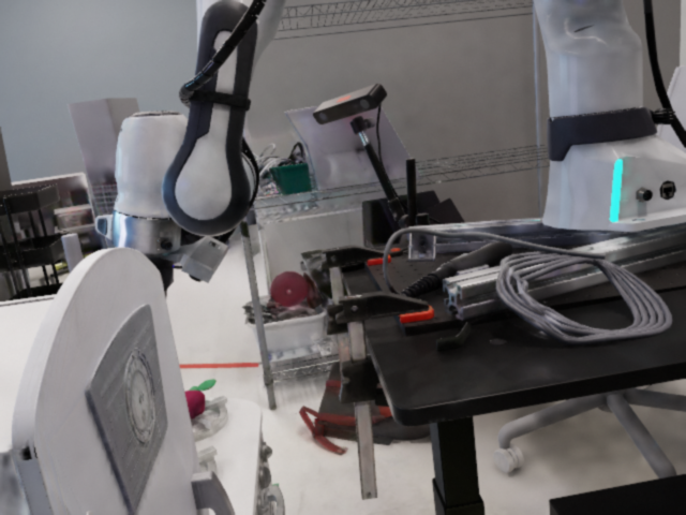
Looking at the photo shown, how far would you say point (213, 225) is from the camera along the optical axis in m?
0.662

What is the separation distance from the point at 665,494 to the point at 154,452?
3.748 feet

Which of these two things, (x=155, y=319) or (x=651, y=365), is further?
(x=651, y=365)

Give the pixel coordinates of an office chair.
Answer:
(512, 458)

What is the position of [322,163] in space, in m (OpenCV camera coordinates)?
(-0.067, -0.301, 1.863)

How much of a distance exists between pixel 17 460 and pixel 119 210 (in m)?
0.548

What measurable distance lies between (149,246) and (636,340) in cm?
56.6

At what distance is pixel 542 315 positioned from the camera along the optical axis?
1.866 ft

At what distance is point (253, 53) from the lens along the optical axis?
0.652 metres

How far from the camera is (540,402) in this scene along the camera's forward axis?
0.490 meters

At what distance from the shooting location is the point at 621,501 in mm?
1152

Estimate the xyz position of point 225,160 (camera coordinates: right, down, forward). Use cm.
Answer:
(-13.1, -10.8, 64.9)

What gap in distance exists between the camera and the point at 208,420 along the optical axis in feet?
3.208

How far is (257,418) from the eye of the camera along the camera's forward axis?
1017mm

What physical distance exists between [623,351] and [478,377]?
13.6 cm

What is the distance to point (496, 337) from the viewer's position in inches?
23.50

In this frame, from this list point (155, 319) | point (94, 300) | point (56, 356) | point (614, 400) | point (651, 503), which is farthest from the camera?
point (614, 400)

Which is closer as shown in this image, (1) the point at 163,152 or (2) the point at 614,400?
(1) the point at 163,152
